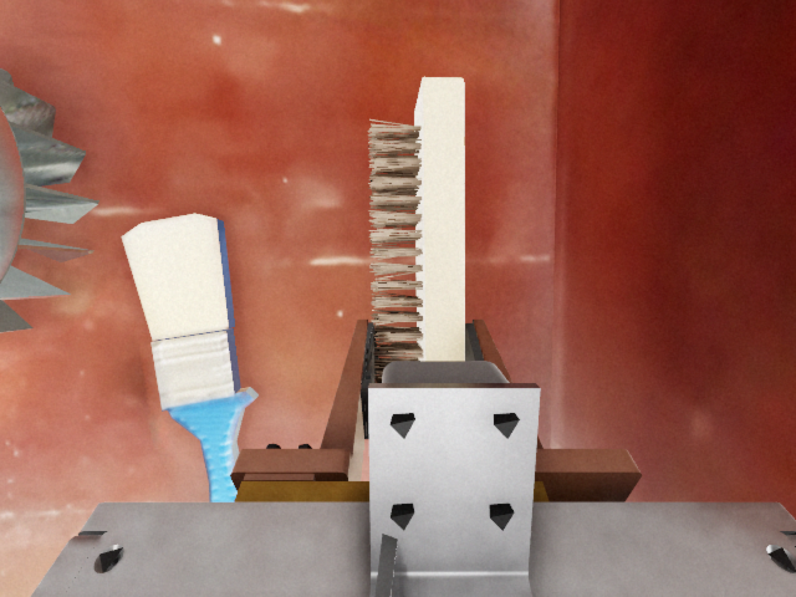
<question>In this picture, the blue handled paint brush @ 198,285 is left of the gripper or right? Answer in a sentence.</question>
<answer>I'd say left.</answer>
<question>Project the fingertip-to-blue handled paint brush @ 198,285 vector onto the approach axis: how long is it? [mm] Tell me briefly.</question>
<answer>Roughly 33 millimeters.</answer>
